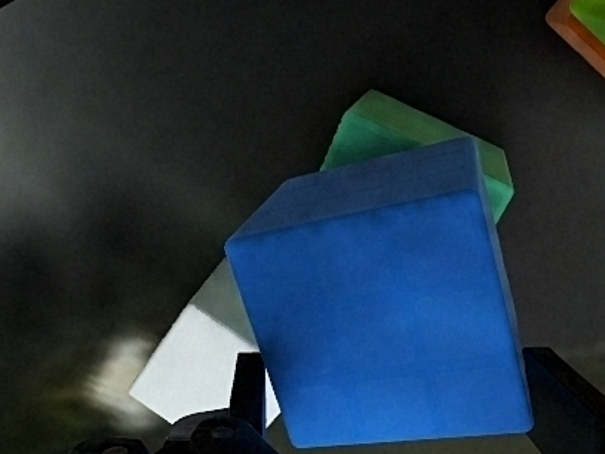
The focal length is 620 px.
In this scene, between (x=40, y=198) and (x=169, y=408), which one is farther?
(x=40, y=198)

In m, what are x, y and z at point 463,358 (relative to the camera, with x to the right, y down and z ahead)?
(0.035, 0.028, 0.135)

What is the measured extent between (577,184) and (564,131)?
0.85 inches

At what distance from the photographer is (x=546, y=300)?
258 millimetres

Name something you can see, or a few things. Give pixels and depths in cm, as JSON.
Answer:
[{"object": "blue puzzle cube", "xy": [353, 310], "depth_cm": 13.8}]

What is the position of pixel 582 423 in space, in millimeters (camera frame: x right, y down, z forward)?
(58, 41, 132)

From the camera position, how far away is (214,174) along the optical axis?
27.2 centimetres

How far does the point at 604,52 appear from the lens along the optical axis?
171 mm

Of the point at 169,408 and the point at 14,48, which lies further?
the point at 14,48

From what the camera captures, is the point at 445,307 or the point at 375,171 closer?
the point at 445,307

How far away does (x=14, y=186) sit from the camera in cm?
29.8

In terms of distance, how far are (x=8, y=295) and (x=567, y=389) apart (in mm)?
282

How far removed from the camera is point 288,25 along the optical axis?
0.795 feet

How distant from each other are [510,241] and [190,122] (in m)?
0.143

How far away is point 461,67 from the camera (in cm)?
23.4

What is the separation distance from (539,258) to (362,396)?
0.451 ft

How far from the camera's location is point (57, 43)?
267 millimetres

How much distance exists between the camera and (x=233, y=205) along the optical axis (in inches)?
10.82
